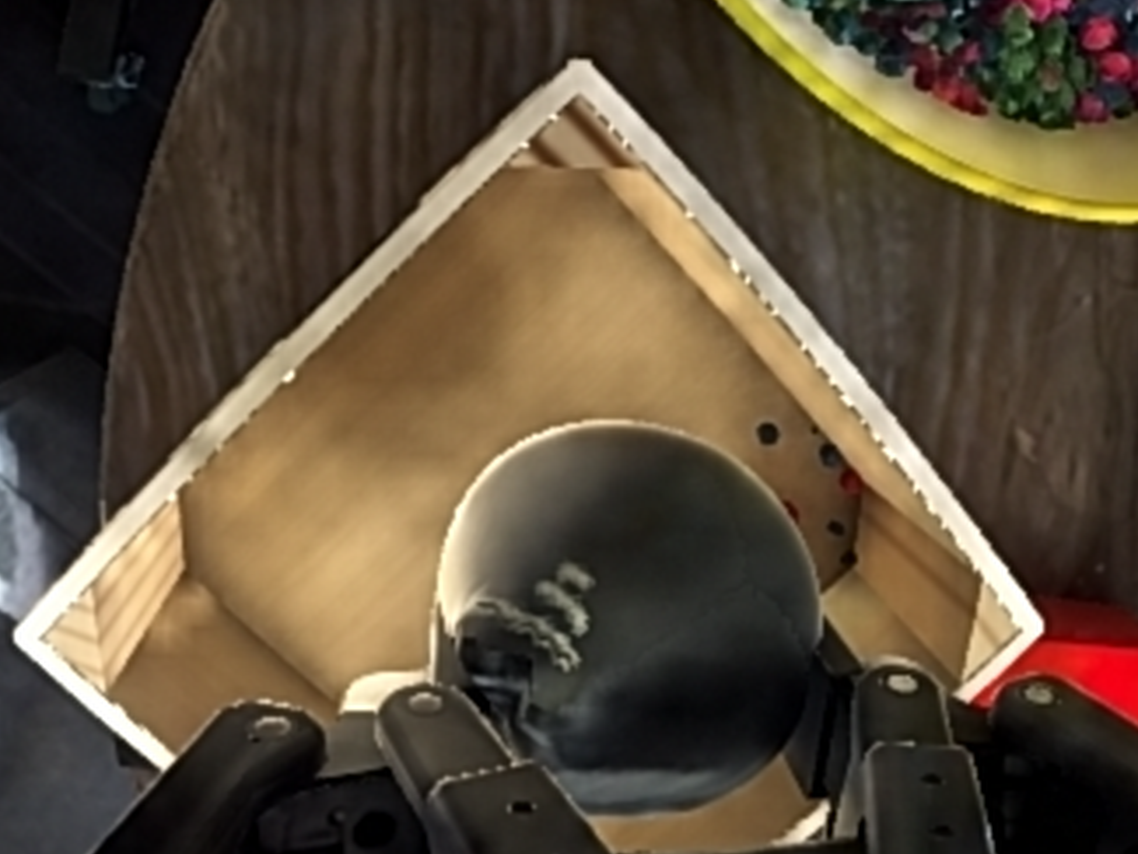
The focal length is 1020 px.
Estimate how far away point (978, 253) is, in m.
0.21
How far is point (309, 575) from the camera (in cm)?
22.0
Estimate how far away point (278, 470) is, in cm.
21.4
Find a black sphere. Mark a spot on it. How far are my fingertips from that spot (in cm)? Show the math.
Where the fingertips would meet: at (612, 628), depth: about 17.0 cm
Black sphere: at (593, 589), depth: about 13.0 cm
Forward = object depth - fingertip depth = 13.0 - 17.0 = -4.0 cm
Right of the fingertips: about -0.9 cm
Down from the fingertips: about -1.2 cm
Distance = sqrt(forward^2 + right^2 + down^2) = sqrt((-4.0)^2 + (-0.9)^2 + (-1.2)^2) = 4.3 cm
